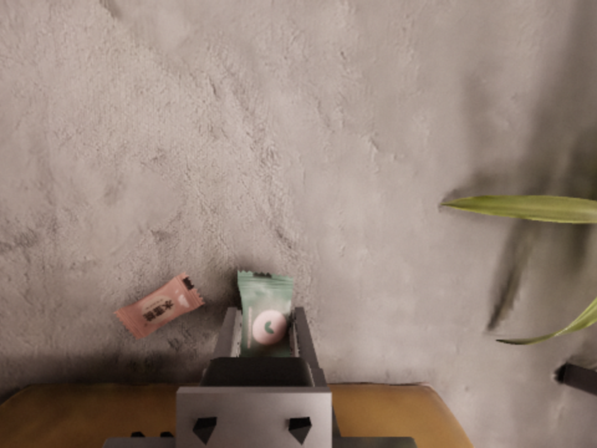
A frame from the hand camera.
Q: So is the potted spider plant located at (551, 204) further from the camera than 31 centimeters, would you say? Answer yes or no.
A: no
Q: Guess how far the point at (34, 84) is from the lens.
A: 13.7 centimeters
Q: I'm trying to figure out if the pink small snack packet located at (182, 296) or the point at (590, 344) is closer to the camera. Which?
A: the pink small snack packet located at (182, 296)
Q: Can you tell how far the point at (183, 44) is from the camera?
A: 14.0 centimeters
